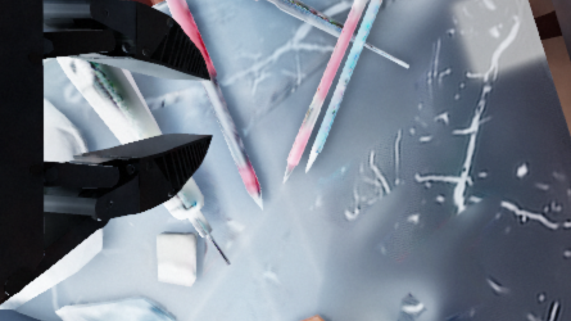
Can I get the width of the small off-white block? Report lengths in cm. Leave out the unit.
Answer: 3.1
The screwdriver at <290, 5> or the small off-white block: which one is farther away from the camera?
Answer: small off-white block
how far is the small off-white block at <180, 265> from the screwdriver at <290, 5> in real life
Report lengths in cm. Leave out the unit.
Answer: 21.5
